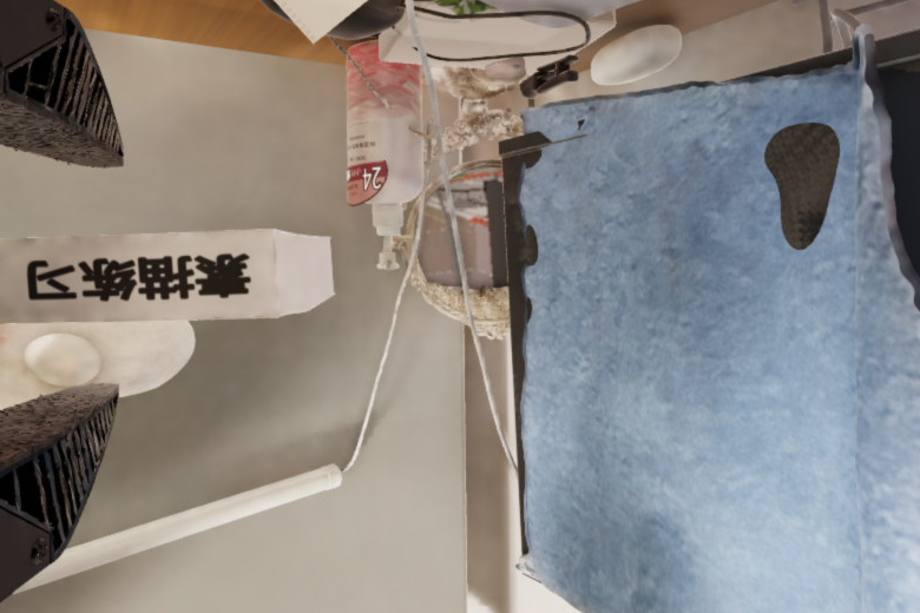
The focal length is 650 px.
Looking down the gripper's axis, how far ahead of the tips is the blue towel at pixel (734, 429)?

15.9 centimetres

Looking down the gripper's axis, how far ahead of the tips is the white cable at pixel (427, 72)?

26.9 centimetres

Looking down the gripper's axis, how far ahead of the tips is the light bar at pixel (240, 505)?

34.4 centimetres

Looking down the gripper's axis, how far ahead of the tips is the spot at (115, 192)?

31.1 centimetres

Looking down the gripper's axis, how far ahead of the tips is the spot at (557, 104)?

27.6 centimetres

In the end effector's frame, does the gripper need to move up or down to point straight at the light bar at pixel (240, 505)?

down

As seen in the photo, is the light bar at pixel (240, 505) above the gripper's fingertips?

no

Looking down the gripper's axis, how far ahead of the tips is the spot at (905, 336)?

5.6 centimetres

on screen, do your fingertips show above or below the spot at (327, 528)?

above

